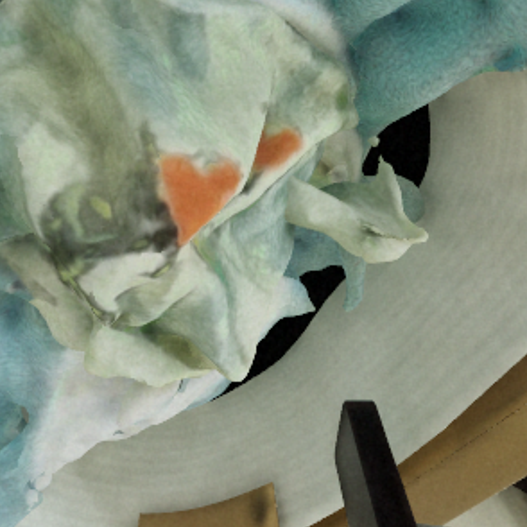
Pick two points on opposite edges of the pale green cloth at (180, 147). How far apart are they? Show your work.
Real size ≈ 15.7 cm
Endpoints: (66, 347), (262, 5)
Size in pixels = √((262 − 66)² + (347 − 5)²) = 394 px
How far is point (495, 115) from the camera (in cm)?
23.7
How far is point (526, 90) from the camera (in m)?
0.209
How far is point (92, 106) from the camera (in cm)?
16.5
